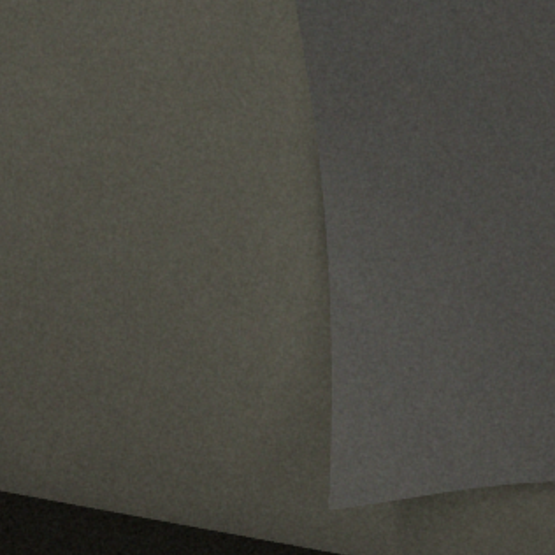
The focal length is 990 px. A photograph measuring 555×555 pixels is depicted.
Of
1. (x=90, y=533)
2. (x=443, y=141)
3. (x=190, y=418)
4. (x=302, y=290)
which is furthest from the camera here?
(x=90, y=533)

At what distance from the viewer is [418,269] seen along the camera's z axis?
0.53 m

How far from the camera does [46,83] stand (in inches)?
22.32

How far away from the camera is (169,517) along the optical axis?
2.462 ft

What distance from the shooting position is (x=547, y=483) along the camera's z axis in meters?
0.60

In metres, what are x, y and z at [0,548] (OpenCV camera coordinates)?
(-0.203, 0.198, 0.757)

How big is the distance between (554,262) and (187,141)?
0.21 m

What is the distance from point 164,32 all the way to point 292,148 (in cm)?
9.2

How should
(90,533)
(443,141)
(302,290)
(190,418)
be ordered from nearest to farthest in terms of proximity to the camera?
1. (443,141)
2. (302,290)
3. (190,418)
4. (90,533)

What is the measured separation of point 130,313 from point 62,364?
0.275 ft

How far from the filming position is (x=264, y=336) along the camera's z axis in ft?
2.02

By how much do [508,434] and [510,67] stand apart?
8.40 inches

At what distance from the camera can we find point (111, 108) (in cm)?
56.0

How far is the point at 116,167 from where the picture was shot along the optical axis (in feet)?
1.91

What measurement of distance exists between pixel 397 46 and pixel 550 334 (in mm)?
175

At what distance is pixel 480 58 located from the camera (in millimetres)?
462

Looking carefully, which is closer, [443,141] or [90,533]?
[443,141]

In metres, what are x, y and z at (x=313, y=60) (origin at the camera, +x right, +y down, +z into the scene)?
(0.018, -0.110, 0.495)

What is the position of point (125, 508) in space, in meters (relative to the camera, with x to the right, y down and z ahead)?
(-0.113, 0.171, 0.764)

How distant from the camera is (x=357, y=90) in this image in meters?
0.49

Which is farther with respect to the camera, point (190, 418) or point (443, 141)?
point (190, 418)
